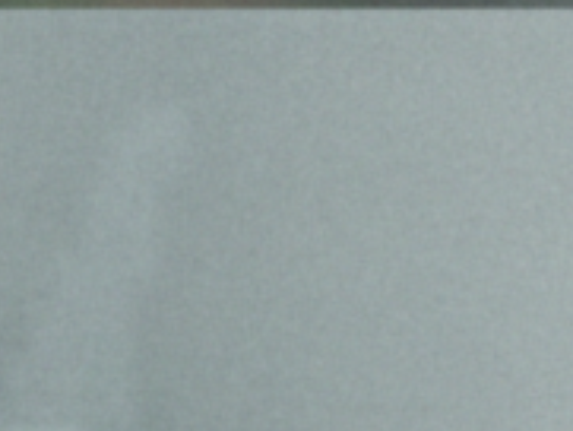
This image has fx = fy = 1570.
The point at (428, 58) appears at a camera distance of 223 mm.
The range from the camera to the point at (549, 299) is 204 mm.
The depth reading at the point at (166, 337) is 197 mm.
